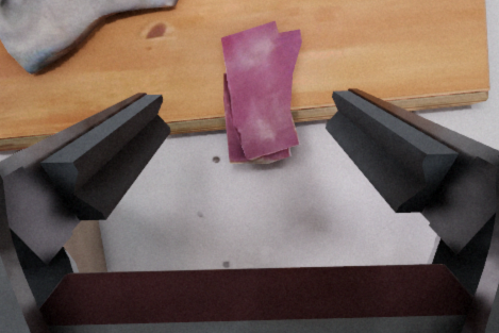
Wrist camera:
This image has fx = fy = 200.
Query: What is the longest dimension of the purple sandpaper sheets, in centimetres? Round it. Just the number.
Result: 11
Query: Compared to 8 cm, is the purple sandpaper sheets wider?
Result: no
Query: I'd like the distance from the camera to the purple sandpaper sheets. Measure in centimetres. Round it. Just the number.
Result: 16
